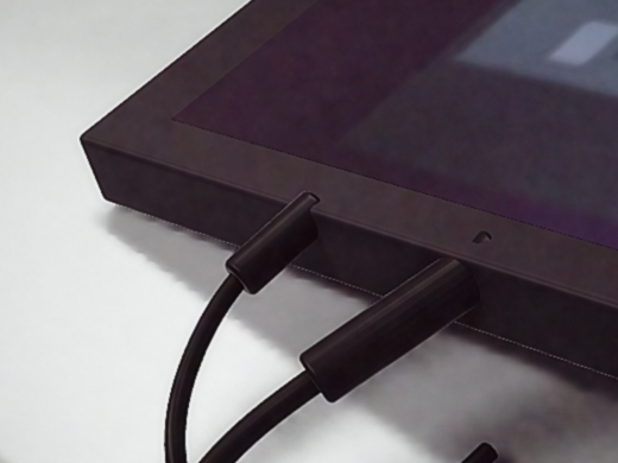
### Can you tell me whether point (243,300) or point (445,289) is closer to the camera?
That's point (445,289).

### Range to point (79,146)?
Point (79,146) sits about 431 millimetres away.

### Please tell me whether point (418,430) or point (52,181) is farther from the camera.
Point (52,181) is the more distant one.

